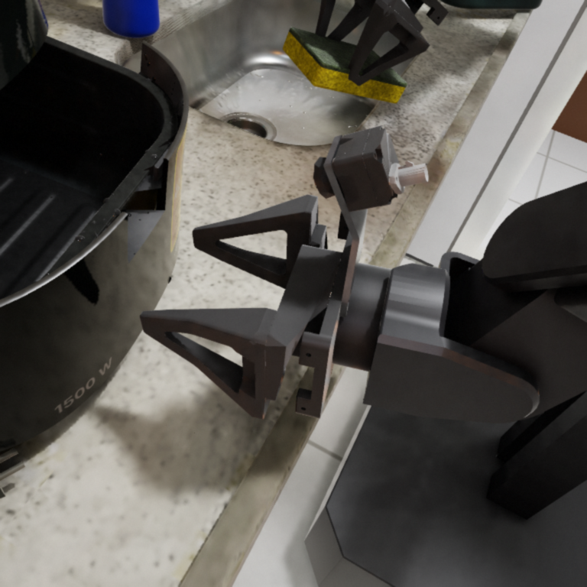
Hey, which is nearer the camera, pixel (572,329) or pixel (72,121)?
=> Depth-wise, of pixel (572,329) and pixel (72,121), the nearer is pixel (572,329).
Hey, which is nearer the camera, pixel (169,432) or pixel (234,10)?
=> Depth-wise, of pixel (169,432) and pixel (234,10), the nearer is pixel (169,432).
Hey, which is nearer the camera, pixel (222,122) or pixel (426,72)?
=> Depth-wise, of pixel (222,122) and pixel (426,72), the nearer is pixel (222,122).
